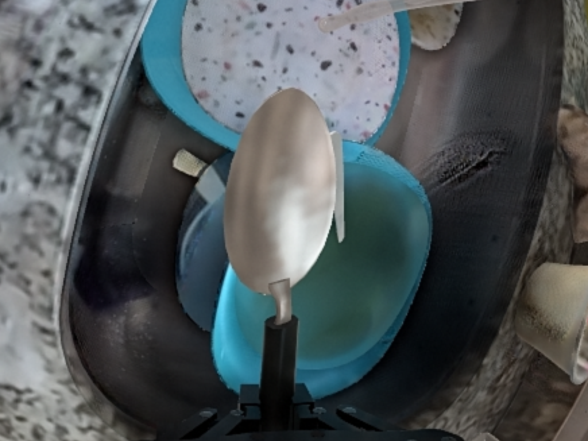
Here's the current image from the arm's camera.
<question>does the tool need to go right to center on the beige tub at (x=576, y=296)
(Y/N)</question>
<answer>Y.</answer>
<question>Would the gripper still be short of the beige tub after advancing 10 cm in the direction it points? (Y/N)</question>
<answer>N.</answer>
<question>Point the gripper at the beige tub: going by the camera picture, up or down?</question>
<answer>Up.</answer>
